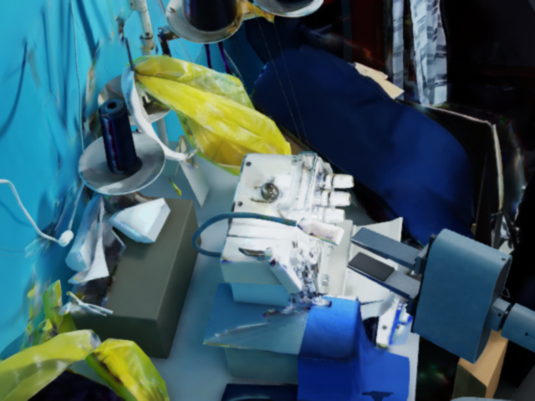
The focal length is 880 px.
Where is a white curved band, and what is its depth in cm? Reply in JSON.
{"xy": [126, 87], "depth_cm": 124.9}
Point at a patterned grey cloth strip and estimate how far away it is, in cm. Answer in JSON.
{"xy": [434, 71], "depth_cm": 203.0}
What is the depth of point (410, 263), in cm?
103.3
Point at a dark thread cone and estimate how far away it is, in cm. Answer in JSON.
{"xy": [120, 140], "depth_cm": 115.7}
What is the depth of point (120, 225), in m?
1.21
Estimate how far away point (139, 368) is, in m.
1.13
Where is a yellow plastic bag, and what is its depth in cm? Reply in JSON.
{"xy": [177, 84], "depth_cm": 126.6}
